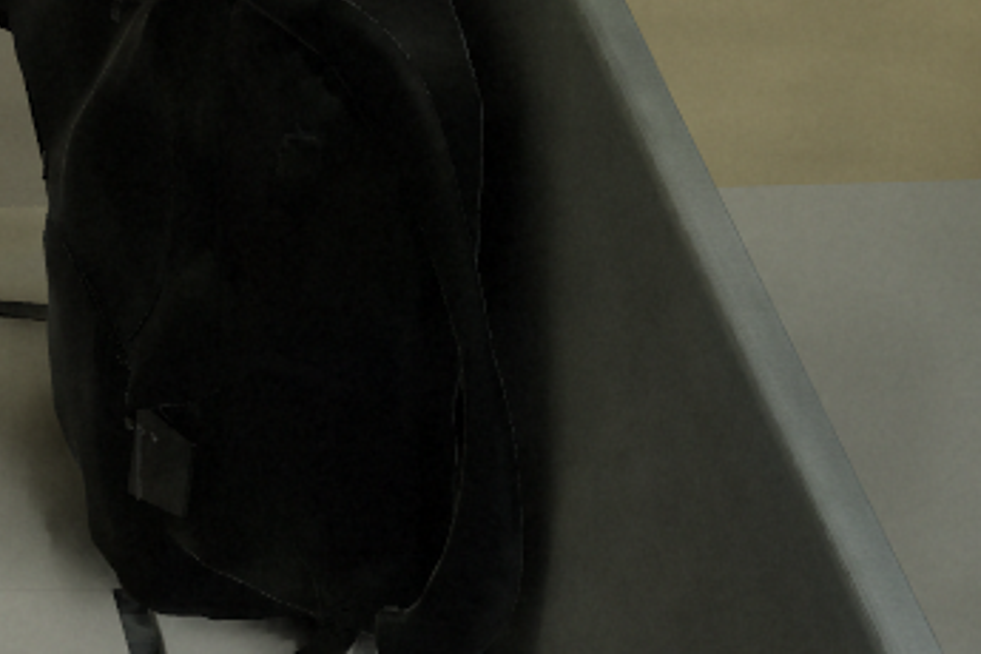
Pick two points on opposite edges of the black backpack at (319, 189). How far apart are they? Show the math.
Actual size ≈ 33.4 cm
Edge pixels: (85, 498), (454, 12)
Size in the image = sqrt((454 - 85)^2 + (498 - 12)^2) = 610 px
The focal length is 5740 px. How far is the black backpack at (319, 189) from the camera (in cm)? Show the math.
Depth = focal length * actual size / size in the image = 5740 * 33.4 / 610 = 314.3 cm
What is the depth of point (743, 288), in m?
2.518
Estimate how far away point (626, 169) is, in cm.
266.7
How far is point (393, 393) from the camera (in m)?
2.882
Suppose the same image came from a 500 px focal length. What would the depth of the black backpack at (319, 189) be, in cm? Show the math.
Depth = focal length * actual size / size in the image = 500 * 33.4 / 610 = 27.4 cm
